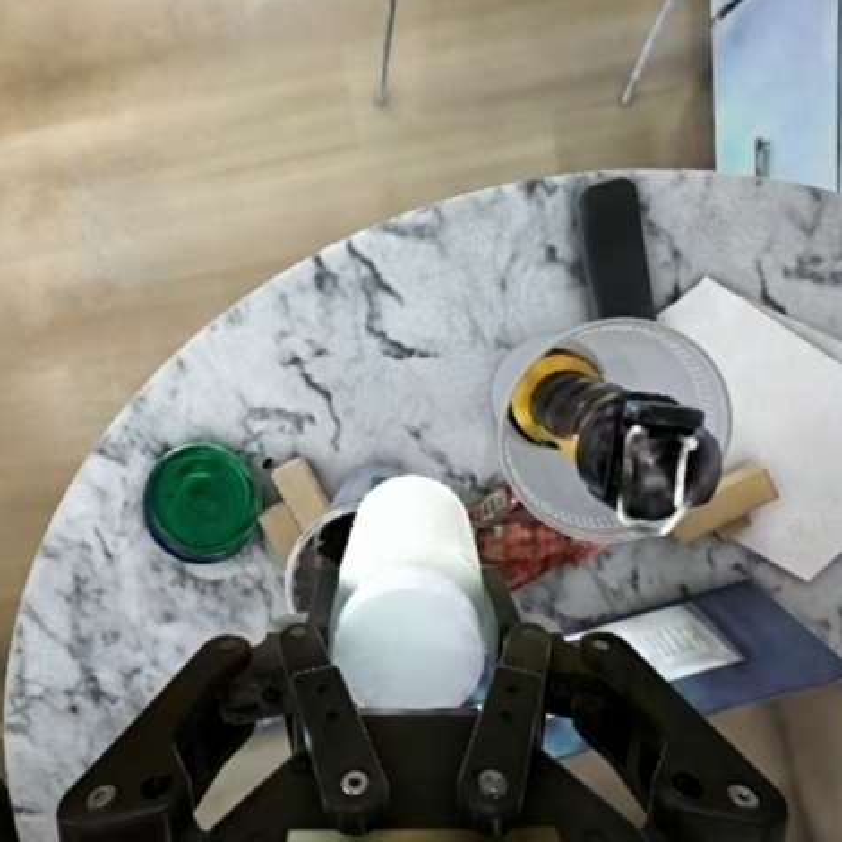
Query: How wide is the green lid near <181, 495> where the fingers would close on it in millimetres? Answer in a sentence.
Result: My estimate is 91 mm.
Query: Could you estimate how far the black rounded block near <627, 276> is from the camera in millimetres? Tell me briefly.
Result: Approximately 376 mm.
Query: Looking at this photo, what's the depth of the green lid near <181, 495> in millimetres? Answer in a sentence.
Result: I'd say 421 mm.
